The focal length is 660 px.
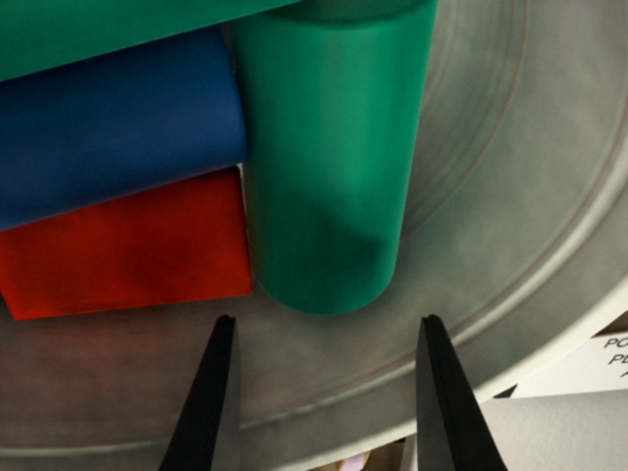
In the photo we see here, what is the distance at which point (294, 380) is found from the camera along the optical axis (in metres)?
0.142

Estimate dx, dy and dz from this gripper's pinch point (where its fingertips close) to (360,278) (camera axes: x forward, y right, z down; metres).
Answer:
(0.006, 0.006, -0.010)

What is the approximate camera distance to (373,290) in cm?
12.4

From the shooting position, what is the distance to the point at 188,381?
0.143 meters

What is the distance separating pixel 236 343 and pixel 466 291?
4.6 centimetres

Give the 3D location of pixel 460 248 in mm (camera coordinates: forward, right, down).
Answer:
(127, 28, 3)

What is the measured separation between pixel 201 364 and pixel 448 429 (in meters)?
0.038

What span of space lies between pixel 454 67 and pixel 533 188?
2.7cm

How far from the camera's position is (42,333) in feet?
0.451

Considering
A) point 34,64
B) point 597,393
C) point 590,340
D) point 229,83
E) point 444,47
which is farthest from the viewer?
point 597,393

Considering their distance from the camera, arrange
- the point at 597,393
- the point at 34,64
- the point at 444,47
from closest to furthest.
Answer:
the point at 34,64 < the point at 444,47 < the point at 597,393

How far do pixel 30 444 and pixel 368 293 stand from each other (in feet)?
0.236

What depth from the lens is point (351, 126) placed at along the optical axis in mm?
91

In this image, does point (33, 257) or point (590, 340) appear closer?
point (33, 257)

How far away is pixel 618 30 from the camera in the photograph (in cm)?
7.7

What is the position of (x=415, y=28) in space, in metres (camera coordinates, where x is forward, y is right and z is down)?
(0.085, 0.013, -0.027)

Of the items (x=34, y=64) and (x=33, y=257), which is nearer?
(x=34, y=64)

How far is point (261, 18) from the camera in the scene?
8.3 centimetres

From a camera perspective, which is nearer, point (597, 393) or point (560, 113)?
point (560, 113)

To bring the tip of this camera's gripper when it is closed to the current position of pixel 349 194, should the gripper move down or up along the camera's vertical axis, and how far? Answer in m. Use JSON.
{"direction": "up", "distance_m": 0.024}

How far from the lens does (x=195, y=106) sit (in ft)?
0.304

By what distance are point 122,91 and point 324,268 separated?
45 mm

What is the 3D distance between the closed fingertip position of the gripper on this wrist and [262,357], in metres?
0.037

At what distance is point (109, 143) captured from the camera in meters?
0.091

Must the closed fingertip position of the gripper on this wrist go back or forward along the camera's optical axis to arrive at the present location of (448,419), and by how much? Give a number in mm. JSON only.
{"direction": "back", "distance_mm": 19}

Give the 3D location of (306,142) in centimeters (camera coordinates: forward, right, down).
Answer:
(9.4, -0.1, -1.3)
